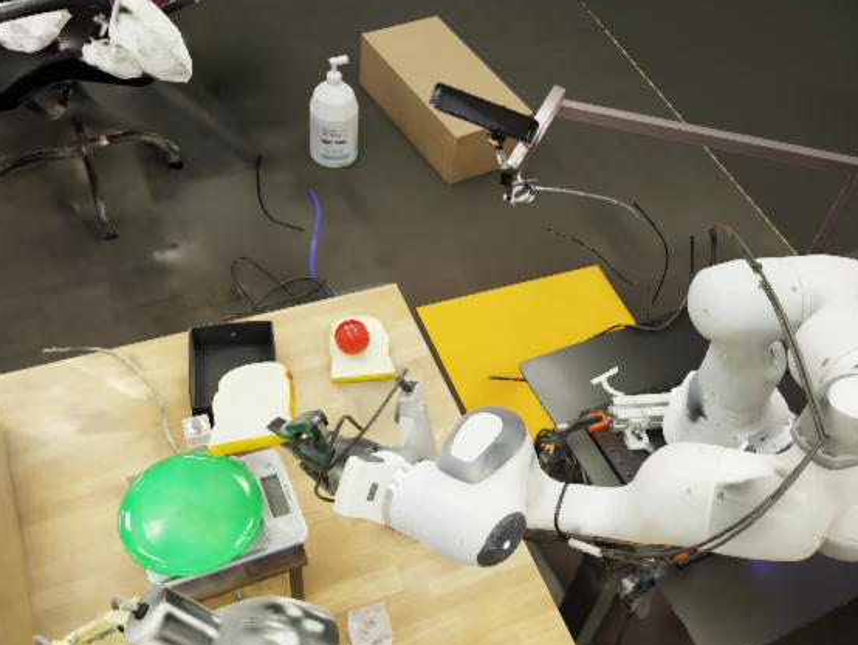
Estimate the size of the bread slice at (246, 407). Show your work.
Physical size ≈ 10.4 cm
Edge pixels: (213, 413), (295, 399)
Size in the image = √((295 − 213)² + (413 − 399)²) = 83 px
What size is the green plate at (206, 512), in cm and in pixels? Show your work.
Physical size ≈ 17.6 cm
Edge pixels: (118, 513), (261, 513)
Size in the image = 261 − 118 = 143 px
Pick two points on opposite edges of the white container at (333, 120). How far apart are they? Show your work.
Physical size ≈ 35.7 cm
Edge pixels: (333, 57), (333, 167)
Size in the image = 167 − 57 = 110 px
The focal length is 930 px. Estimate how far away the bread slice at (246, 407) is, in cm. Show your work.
Distance = focal length × physical size / size in the image = 930 × 10.4 / 83 = 116.5 cm
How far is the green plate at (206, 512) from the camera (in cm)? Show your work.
Distance = focal length × physical size / size in the image = 930 × 17.6 / 143 = 114.5 cm
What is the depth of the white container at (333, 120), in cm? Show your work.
Distance = focal length × physical size / size in the image = 930 × 35.7 / 110 = 301.8 cm
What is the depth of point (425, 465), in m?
1.051
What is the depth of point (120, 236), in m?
2.689
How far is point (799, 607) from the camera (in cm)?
141.4
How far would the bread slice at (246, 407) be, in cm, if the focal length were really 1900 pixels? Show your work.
Distance = focal length × physical size / size in the image = 1900 × 10.4 / 83 = 238.1 cm
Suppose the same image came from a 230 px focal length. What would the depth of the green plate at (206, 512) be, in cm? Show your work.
Distance = focal length × physical size / size in the image = 230 × 17.6 / 143 = 28.3 cm
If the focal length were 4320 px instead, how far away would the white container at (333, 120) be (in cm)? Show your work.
Distance = focal length × physical size / size in the image = 4320 × 35.7 / 110 = 1402.0 cm
